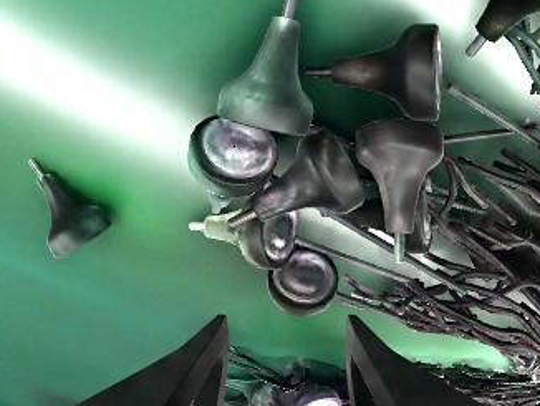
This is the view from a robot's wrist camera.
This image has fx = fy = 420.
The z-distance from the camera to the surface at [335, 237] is 0.16 m.
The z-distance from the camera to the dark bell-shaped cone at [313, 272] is 0.15 m.
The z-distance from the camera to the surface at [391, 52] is 0.10 m.
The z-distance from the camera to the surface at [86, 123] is 0.14 m.
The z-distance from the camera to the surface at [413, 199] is 0.11 m.
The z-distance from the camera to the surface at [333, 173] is 0.11 m.
